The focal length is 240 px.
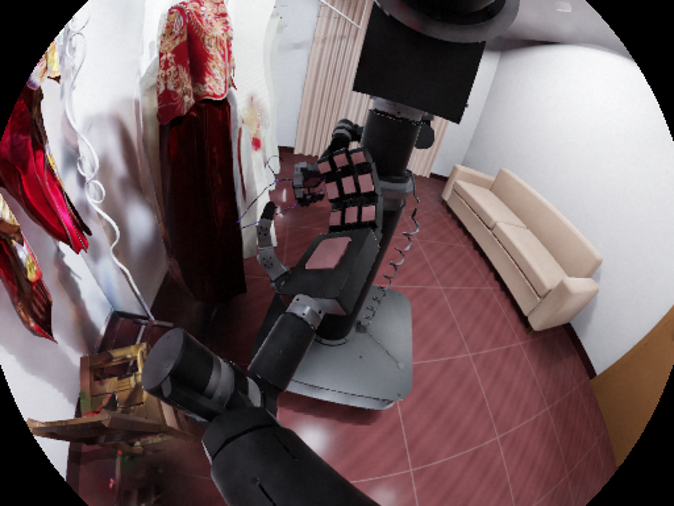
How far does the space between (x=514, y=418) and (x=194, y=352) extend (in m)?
1.77

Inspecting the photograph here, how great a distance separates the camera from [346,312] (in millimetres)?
296

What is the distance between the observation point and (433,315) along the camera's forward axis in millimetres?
1567

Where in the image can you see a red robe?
[195, 30]

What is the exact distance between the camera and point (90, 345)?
722 millimetres

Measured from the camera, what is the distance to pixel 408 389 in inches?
29.96

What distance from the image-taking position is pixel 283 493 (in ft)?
0.26

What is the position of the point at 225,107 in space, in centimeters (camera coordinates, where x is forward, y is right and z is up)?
(77.5, -43.8, 57.3)

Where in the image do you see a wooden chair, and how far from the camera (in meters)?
(130,427), 0.330 meters

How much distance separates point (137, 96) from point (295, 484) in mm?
1322

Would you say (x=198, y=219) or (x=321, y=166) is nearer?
(x=321, y=166)

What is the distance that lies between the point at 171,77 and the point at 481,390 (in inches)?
84.06

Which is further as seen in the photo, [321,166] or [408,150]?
[408,150]

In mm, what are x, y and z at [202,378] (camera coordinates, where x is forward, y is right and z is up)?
(158, -108, -101)

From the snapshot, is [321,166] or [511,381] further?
[511,381]

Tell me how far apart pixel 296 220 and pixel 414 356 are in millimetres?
1426

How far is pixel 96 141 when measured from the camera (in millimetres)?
512

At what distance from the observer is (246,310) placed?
52.03 inches

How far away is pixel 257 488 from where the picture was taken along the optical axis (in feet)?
0.27
